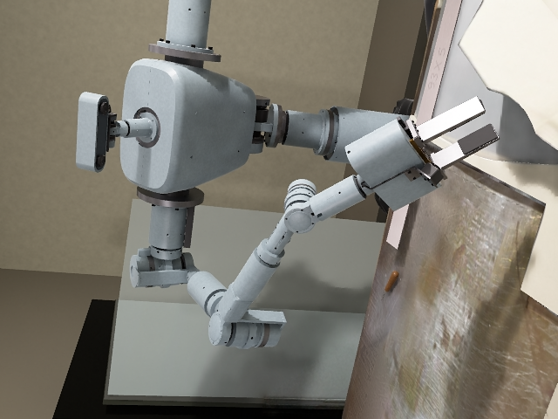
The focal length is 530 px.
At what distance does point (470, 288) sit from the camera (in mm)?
979

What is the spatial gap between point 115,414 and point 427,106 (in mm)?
1558

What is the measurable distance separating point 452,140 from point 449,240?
0.199 m

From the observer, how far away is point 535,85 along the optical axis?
72.2cm

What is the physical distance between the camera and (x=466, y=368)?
969mm

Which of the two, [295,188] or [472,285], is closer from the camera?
[295,188]

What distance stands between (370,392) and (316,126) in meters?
0.733

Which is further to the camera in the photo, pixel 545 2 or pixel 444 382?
pixel 444 382

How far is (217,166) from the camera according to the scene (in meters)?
1.314

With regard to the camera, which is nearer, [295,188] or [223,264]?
[295,188]

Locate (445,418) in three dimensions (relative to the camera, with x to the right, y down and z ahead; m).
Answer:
(0.320, 0.401, 1.017)

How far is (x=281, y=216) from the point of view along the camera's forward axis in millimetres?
2369

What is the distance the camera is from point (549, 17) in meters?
0.754

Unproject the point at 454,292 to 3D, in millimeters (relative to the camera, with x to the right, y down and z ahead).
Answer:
(341, 162, 1030)

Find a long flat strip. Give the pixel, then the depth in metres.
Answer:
(434, 70), 1.138 metres

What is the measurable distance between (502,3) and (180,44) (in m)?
0.674

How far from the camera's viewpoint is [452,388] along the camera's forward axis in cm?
100.4

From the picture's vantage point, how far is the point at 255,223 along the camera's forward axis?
2318mm
